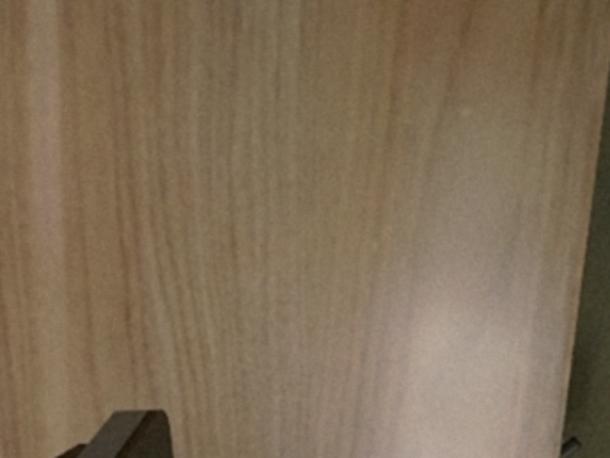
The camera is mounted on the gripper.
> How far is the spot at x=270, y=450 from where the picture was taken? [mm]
Approximately 422 millimeters.
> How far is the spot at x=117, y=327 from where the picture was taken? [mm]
Approximately 419 millimeters.
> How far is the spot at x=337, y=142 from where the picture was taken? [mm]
Approximately 391 millimeters.
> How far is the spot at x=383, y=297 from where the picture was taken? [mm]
Approximately 402 millimeters.
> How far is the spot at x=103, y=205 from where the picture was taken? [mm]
Approximately 408 millimeters.
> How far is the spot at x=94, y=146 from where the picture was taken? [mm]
Approximately 404 millimeters.
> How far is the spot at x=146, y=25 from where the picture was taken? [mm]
The camera is 391 millimeters from the spot at x=146, y=25.
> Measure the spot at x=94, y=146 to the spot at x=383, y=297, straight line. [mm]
Just about 131 millimeters.
